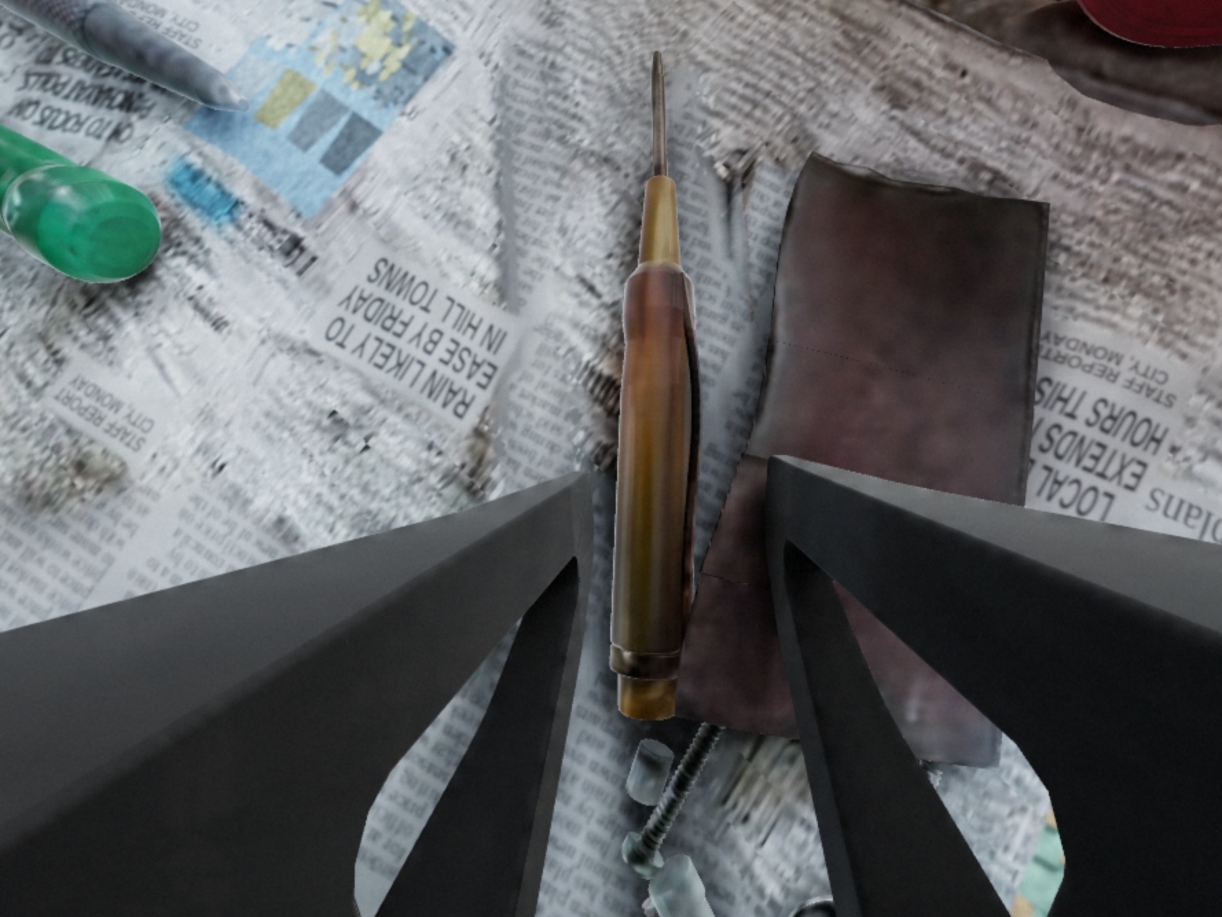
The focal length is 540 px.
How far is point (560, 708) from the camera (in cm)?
6.5
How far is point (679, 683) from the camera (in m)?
0.079
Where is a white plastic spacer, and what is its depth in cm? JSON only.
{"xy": [646, 776], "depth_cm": 8.3}
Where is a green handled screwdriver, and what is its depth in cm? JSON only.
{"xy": [55, 197], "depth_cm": 9.2}
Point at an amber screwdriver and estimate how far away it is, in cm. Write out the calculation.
Position in the image: (649, 305)
Opposite edges: (649, 720), (669, 178)
Size in pixels = √((669 - 649)² + (720 - 178)²) = 542 px
Physical size ≈ 9.2 cm
Distance = focal length · physical size / size in pixels = 540 · 9.2 / 542 = 9.2 cm
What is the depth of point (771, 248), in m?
0.110
